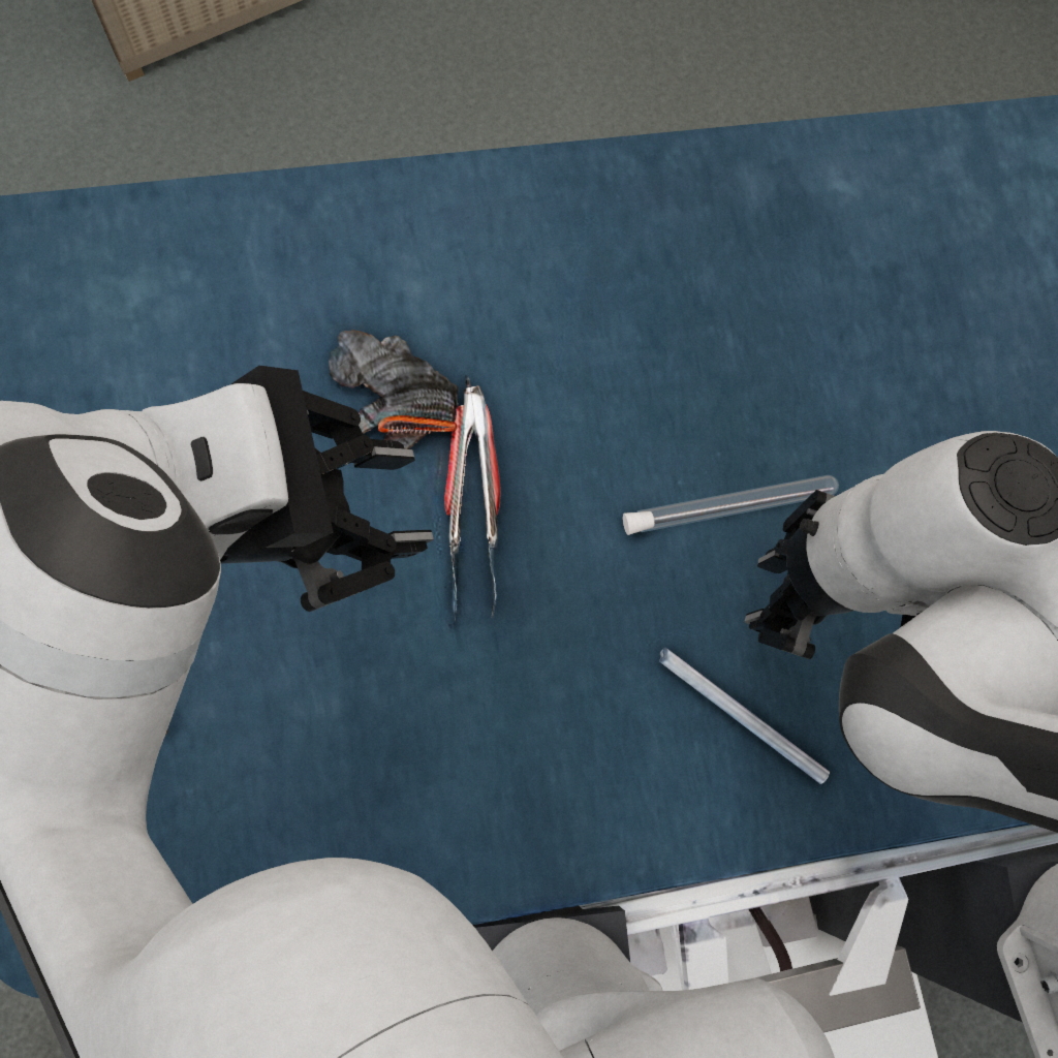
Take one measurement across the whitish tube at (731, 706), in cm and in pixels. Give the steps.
Real span ≈ 18.9 cm
Opposite edges: (660, 652), (826, 778)
Apparent span = √((826 − 660)² + (778 − 652)²) = 208 px
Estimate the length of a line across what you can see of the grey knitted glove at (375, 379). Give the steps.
Real span ≈ 12.6 cm
Opposite edges: (337, 346), (434, 431)
Apparent span = √((434 − 337)² + (431 − 346)²) = 129 px
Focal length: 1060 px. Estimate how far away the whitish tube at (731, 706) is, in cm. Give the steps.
Depth = focal length × real span / apparent span = 1060 × 18.9 / 208 = 96.3 cm
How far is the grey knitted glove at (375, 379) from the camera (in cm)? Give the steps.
Depth = focal length × real span / apparent span = 1060 × 12.6 / 129 = 103.5 cm
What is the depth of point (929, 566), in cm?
63.0
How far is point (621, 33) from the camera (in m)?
1.979
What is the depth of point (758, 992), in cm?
60.2
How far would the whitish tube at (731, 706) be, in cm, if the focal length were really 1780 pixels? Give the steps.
Depth = focal length × real span / apparent span = 1780 × 18.9 / 208 = 161.7 cm
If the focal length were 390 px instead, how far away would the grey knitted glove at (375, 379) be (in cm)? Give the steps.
Depth = focal length × real span / apparent span = 390 × 12.6 / 129 = 38.1 cm
